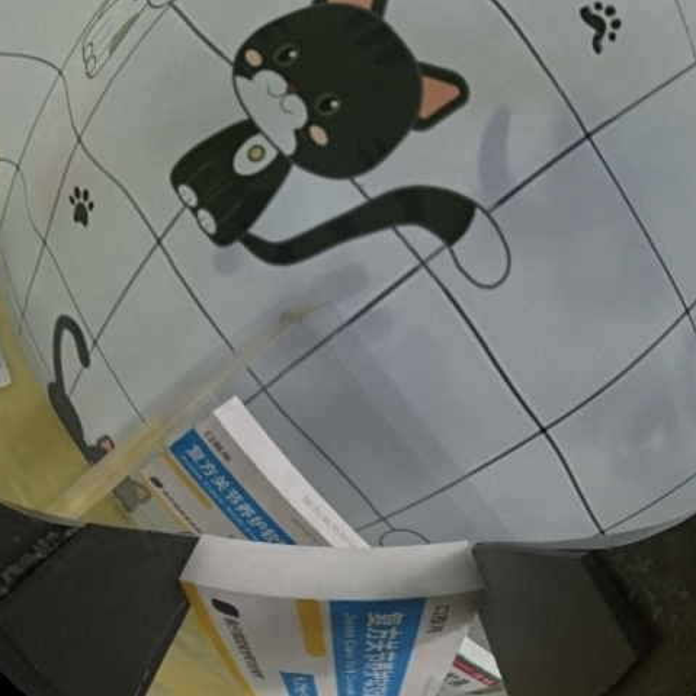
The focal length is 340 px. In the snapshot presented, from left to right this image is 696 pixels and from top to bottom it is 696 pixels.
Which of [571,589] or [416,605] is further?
[416,605]

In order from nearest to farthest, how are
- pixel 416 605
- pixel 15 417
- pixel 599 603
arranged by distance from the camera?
pixel 599 603, pixel 416 605, pixel 15 417

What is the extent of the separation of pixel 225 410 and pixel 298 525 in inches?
2.36

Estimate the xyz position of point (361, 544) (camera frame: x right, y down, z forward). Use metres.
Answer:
(0.006, 0.099, 0.155)

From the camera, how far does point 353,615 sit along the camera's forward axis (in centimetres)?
7.2

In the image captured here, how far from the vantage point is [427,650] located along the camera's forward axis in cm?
7.8

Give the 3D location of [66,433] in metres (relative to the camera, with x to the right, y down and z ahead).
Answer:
(-0.303, 0.098, 0.277)

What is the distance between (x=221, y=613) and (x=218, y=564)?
0.055ft

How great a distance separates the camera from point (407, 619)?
7.2cm

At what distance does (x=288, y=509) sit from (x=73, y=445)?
304 mm

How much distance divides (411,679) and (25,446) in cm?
37.3

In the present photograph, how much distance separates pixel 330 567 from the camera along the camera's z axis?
81 millimetres

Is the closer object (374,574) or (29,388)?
(374,574)

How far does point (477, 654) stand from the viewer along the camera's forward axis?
6.25 inches

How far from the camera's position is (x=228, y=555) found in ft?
0.27

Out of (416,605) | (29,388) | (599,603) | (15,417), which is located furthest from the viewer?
(29,388)

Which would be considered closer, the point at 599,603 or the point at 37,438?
the point at 599,603

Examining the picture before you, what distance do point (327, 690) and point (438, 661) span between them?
0.157ft

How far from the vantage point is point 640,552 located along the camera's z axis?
2.6 cm

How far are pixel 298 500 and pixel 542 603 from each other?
4.56 inches

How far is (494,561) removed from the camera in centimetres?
6.6

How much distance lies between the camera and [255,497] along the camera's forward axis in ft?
0.46

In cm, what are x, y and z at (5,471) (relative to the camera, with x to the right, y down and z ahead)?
(-32.5, 12.5, 19.6)
